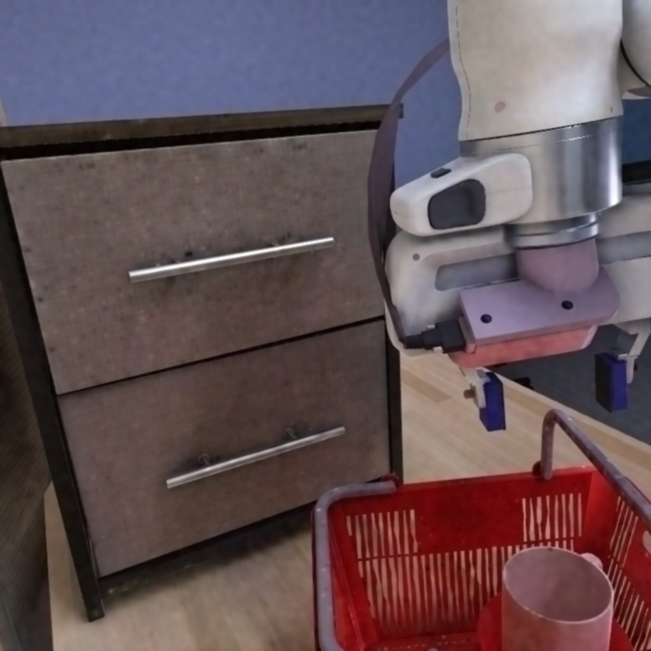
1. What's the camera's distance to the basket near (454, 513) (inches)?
Around 20.5 inches
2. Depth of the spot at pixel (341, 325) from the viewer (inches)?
Around 24.8 inches
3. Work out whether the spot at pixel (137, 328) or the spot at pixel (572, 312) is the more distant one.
The spot at pixel (137, 328)
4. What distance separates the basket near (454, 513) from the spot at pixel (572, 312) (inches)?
Around 10.7 inches
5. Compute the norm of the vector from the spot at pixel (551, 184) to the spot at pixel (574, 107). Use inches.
Around 1.5 inches
